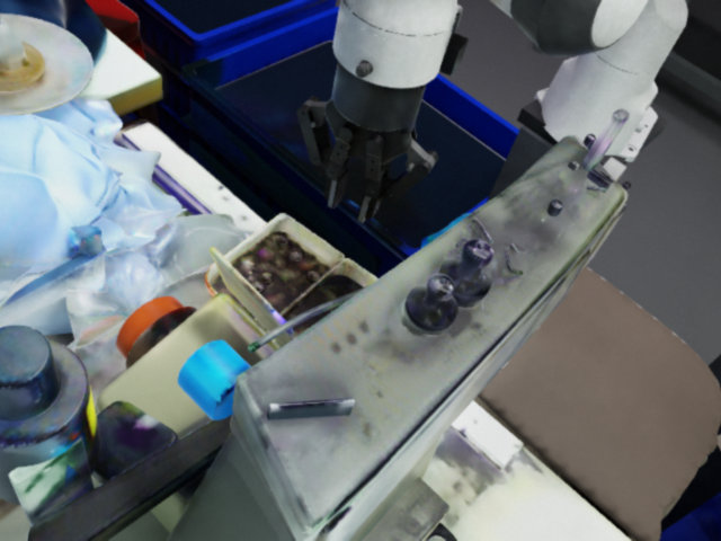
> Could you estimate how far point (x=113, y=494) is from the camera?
It's about 49.5 centimeters away.
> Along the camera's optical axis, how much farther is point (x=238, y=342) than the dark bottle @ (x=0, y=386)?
The gap is 21.1 centimeters.
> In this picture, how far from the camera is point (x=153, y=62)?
Point (x=153, y=62) sits about 184.3 centimeters away.
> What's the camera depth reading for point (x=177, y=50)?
It's roughly 174.0 centimeters from the lens.
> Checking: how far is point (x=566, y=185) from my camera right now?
Depth: 52.9 centimeters.
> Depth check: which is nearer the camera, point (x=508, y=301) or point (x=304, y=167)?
That would be point (x=508, y=301).
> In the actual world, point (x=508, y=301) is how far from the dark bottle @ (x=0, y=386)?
Somewhere around 31.1 centimeters.
